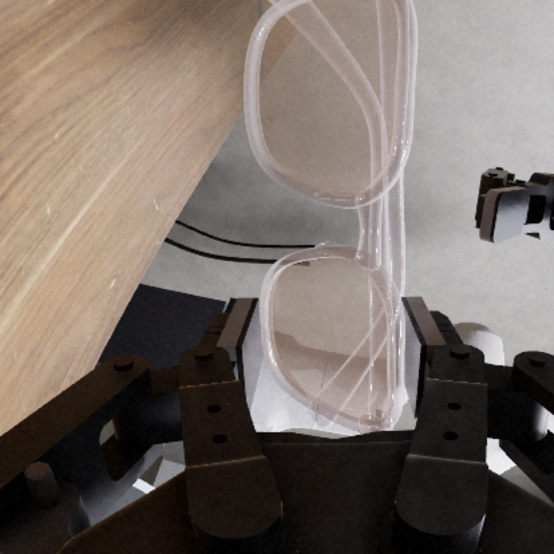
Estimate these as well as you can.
gripper centering move for the spot at (x=130, y=182): 15.1 cm to the left / 1.7 cm up.
remaining gripper advance to the spot at (x=130, y=182): 22.2 cm.
